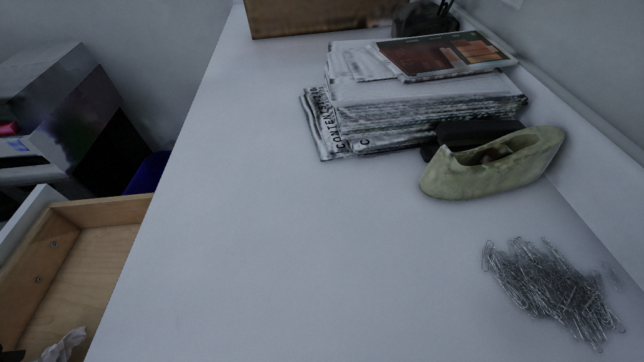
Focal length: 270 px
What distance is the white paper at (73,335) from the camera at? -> About 398 mm.
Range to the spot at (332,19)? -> About 767 mm.
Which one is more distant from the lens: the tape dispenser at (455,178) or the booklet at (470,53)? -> The booklet.
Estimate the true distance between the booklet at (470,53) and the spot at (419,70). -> About 113 mm.
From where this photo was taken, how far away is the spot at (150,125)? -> About 1410 mm.
